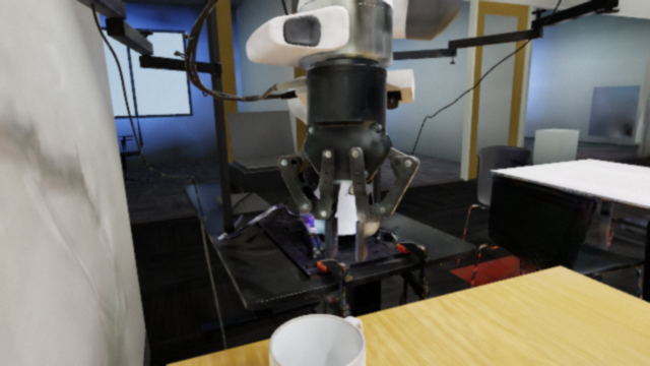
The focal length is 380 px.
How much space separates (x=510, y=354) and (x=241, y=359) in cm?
36.4

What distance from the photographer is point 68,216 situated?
70.9 centimetres

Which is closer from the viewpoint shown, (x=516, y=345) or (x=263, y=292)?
(x=516, y=345)

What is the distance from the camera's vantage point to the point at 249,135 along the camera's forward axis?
5.909 ft

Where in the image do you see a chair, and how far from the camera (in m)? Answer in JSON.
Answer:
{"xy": [525, 214], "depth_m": 1.506}

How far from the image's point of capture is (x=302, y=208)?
36.4cm

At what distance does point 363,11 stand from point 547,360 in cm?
49.5

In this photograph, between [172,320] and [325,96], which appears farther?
[172,320]

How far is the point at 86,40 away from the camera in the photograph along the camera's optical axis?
1.120 metres

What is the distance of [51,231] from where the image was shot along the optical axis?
1.974 feet

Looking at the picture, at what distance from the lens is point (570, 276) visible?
73.3 cm

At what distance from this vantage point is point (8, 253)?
44.3 cm

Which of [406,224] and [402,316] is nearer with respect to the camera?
[402,316]

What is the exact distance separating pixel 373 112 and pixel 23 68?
0.559 meters

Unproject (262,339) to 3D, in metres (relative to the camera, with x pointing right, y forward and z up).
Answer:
(-0.304, 1.839, -0.759)

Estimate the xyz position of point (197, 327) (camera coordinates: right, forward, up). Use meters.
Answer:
(-0.656, 1.943, -0.745)

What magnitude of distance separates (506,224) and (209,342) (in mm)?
1453

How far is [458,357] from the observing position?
1.663 feet
